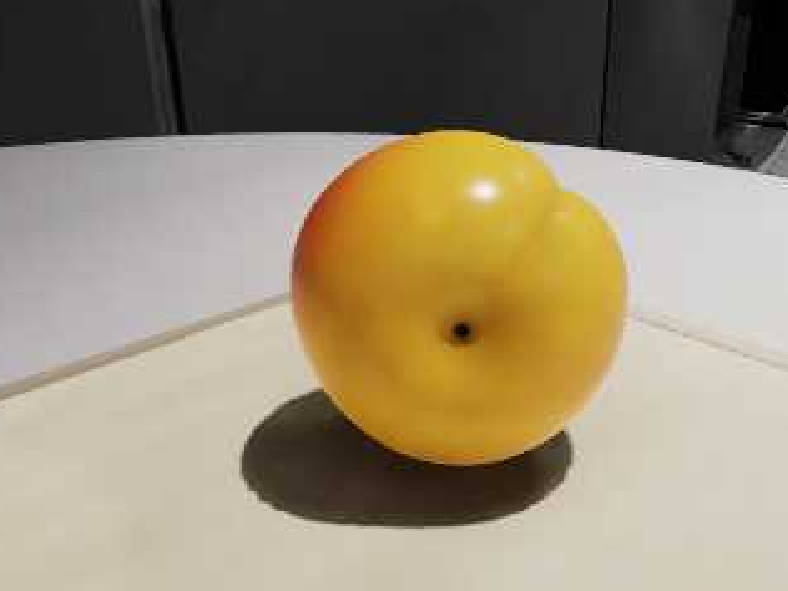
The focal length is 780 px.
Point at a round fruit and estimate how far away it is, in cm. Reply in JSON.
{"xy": [427, 297], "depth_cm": 12.0}
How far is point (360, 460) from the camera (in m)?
0.15
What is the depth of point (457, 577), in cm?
12.4
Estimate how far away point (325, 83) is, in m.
1.18
